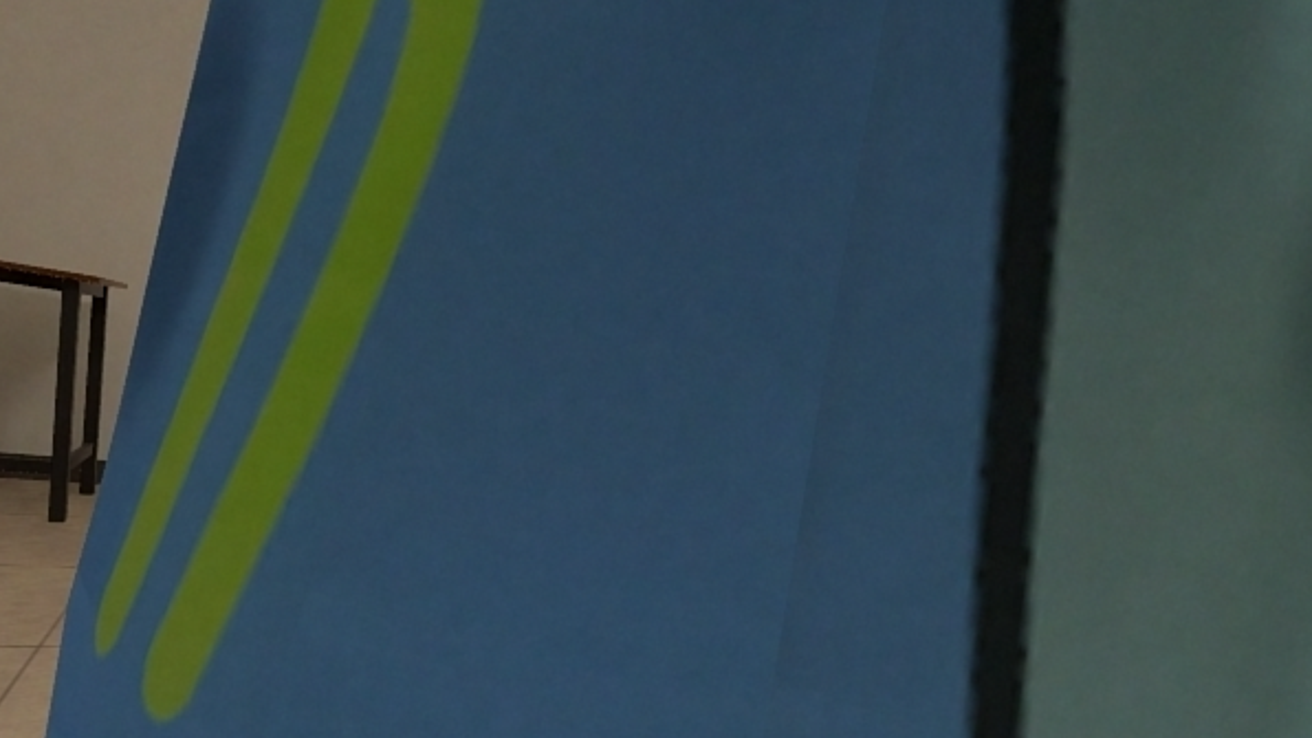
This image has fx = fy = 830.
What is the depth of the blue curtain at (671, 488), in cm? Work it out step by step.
Physical size ≈ 2.5 cm
Edge pixels: (548, 467), (801, 510)
Size in the image = sqrt((801 - 548)^2 + (510 - 467)^2) = 257 px
Depth = focal length * physical size / size in the image = 830 * 2.5 / 257 = 8.1 cm
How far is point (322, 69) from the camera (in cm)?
10.9
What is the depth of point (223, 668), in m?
0.091
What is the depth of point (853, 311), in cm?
7.8
